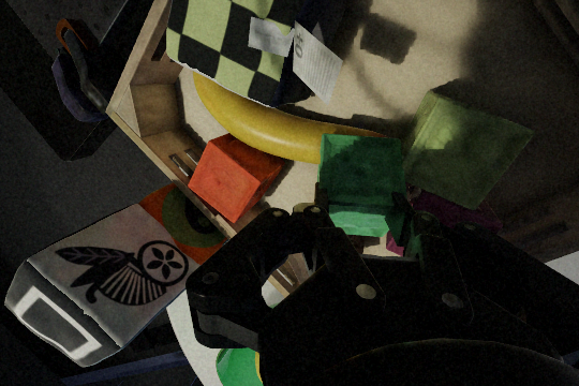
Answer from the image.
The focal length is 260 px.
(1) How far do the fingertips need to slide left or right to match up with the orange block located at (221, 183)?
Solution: 106 mm to the left
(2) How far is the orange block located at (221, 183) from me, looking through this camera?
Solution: around 218 mm
